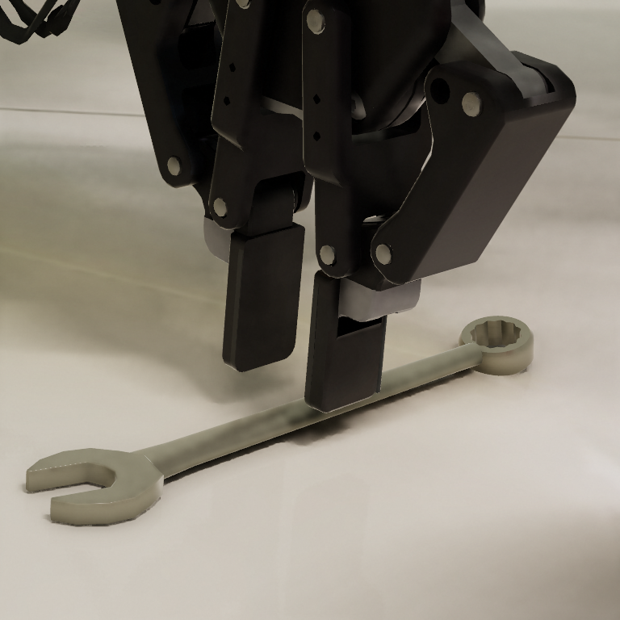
[request] What's the camera's distance to the grey combination wrench near (119, 471) in metres?
[reply] 0.481m
[request] What's the camera's distance to the spot at (324, 33) in metres?
[reply] 0.464m
[request] What's the camera's distance to the spot at (459, 369) in metres?
[reply] 0.560m
